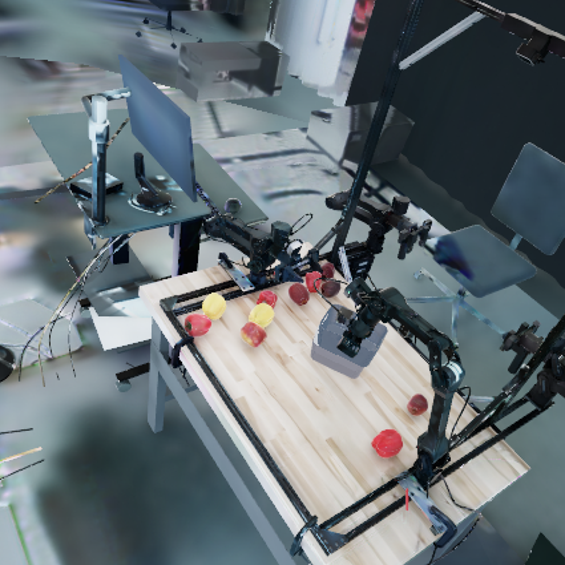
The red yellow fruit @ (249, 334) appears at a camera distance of 1.82 metres.
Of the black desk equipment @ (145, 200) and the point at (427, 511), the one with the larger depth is the black desk equipment @ (145, 200).
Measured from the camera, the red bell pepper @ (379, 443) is 1.59 metres away.
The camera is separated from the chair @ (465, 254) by 3.18 metres.
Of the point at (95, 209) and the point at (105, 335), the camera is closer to the point at (95, 209).
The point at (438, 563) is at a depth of 2.27 metres.
